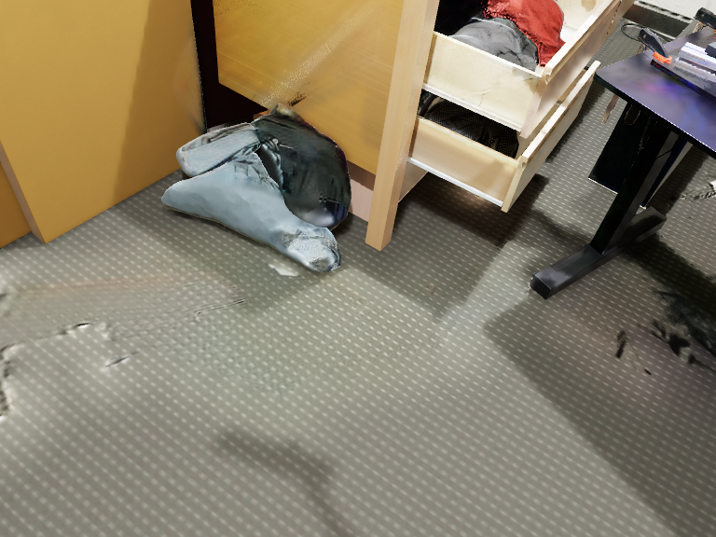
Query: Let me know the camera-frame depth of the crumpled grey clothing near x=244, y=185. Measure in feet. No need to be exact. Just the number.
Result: 6
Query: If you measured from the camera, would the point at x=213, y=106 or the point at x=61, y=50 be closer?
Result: point at x=61, y=50
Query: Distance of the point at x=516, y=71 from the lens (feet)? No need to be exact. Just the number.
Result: 5
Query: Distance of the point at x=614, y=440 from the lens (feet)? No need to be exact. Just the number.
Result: 5
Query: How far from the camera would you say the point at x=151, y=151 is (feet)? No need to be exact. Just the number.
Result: 7
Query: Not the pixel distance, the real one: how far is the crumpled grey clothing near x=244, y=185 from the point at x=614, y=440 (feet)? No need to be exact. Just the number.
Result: 4
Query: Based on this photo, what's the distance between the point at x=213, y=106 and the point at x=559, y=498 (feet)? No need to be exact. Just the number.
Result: 5
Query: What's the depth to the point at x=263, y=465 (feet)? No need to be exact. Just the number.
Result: 5
